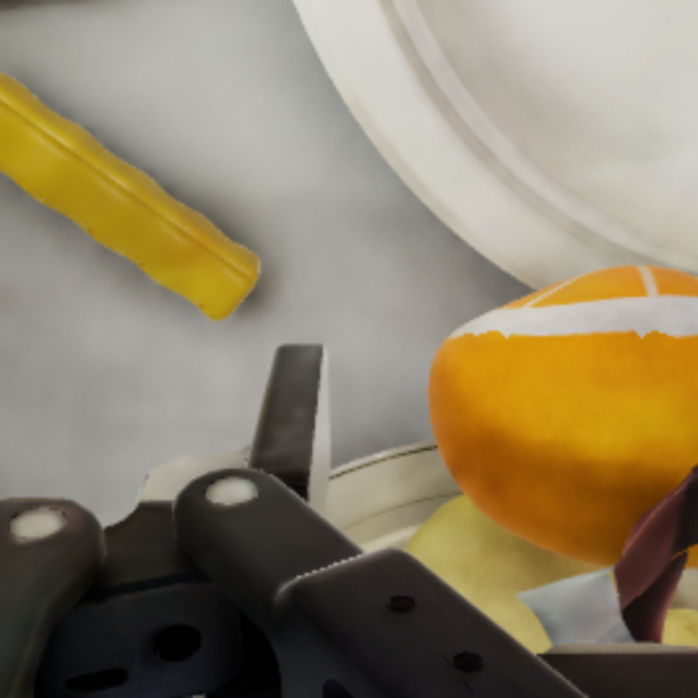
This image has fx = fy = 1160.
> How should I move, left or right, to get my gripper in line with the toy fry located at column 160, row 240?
left
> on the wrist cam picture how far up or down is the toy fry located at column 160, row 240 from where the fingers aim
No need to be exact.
up: 1 cm
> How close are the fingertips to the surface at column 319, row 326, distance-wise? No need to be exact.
6 cm
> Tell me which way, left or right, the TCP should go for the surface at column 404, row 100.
left
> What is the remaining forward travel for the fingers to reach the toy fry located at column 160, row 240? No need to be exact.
3 cm
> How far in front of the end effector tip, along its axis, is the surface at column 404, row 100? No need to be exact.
2 cm
